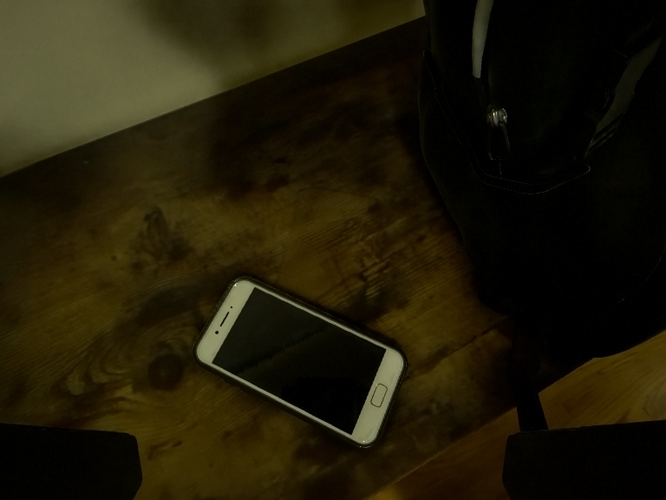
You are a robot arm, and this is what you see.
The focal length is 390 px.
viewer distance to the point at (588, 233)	23.7 cm
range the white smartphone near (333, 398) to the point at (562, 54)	22.3 cm
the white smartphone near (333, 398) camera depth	25.7 cm
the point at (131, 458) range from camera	7.5 cm
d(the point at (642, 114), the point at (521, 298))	12.6 cm
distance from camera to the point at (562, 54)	14.7 cm
